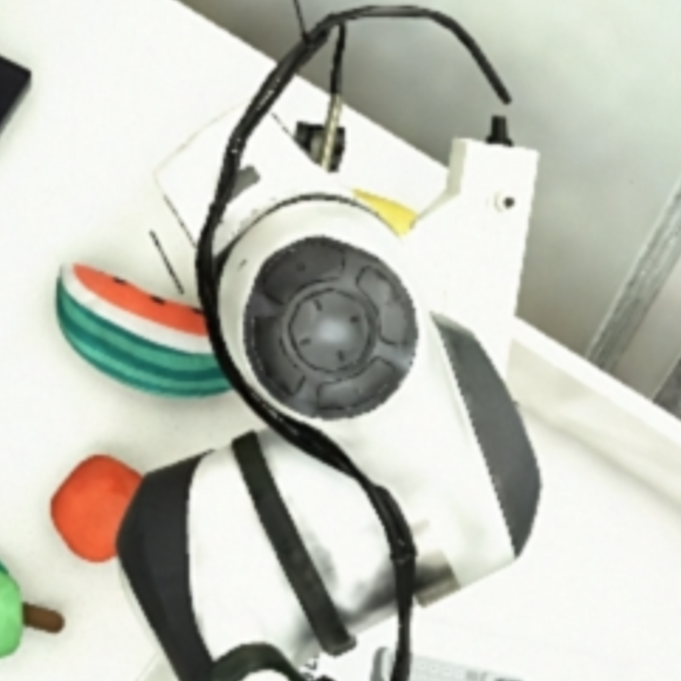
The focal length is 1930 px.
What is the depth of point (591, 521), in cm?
125.3
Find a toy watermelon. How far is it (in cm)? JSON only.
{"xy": [162, 329], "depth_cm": 107.7}
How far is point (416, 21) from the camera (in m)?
1.231
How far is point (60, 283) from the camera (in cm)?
110.6
